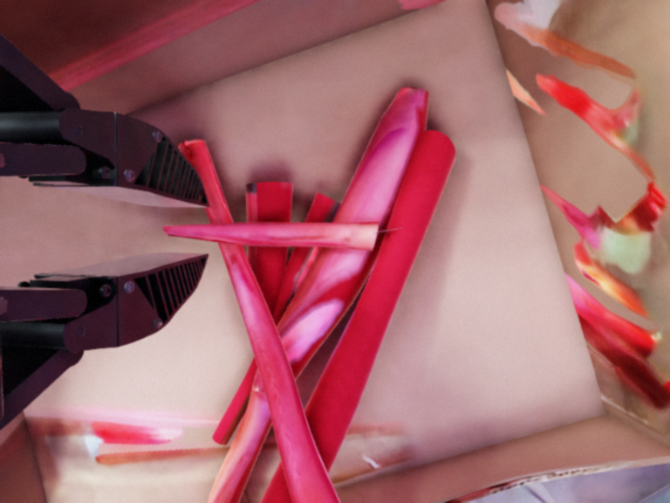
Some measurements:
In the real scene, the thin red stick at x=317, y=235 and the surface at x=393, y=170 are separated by 0.048 m, point to point.
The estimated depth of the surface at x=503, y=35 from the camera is 0.191 m.
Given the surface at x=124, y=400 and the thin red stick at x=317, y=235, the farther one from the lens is the surface at x=124, y=400.
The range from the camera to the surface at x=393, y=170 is 0.182 m.
